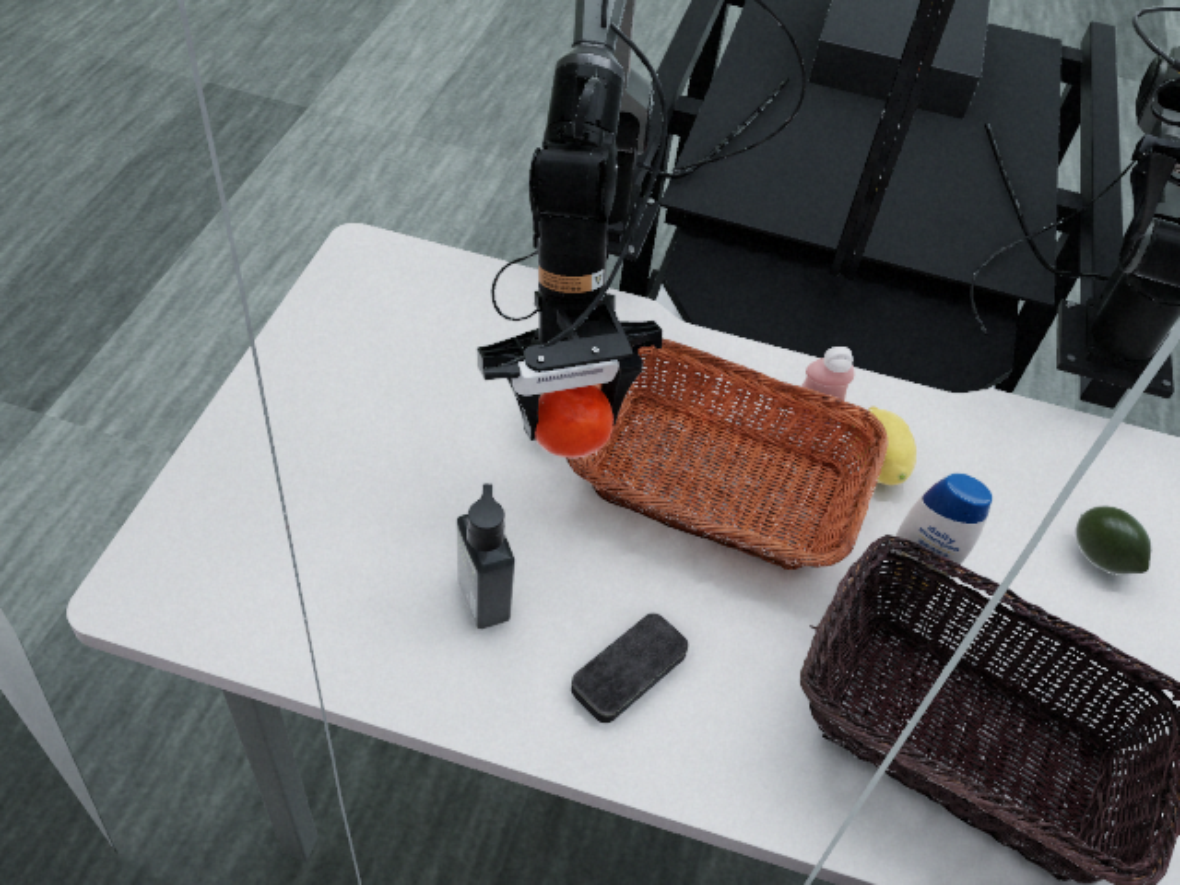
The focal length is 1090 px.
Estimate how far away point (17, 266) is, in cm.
229.5
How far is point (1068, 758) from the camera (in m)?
0.960
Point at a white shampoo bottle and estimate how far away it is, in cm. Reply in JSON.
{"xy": [959, 504], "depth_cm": 92.2}
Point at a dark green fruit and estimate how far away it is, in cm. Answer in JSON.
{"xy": [1125, 554], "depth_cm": 105.1}
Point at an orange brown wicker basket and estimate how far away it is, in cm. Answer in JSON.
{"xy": [849, 491], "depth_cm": 109.4}
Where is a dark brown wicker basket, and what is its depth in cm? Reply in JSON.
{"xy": [1145, 850], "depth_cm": 82.1}
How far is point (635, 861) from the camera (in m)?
1.613
